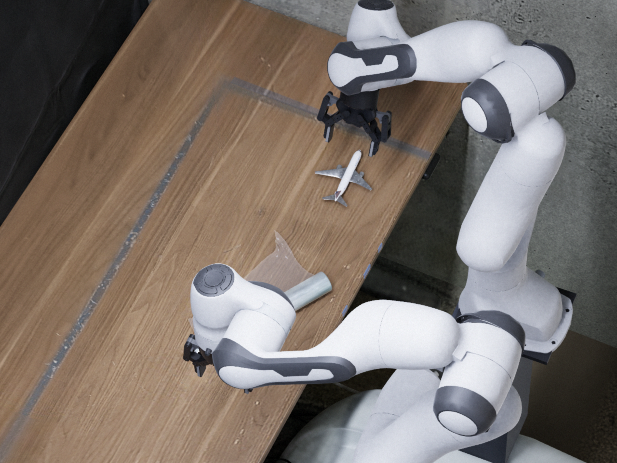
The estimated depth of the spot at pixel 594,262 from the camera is 5.2 m.
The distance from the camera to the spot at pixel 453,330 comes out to 3.6 m.
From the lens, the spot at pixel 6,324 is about 4.5 m away.
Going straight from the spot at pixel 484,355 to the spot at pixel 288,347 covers 0.9 m.
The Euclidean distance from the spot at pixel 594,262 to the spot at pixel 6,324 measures 1.4 m.
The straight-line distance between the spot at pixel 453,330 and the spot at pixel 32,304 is 1.2 m.
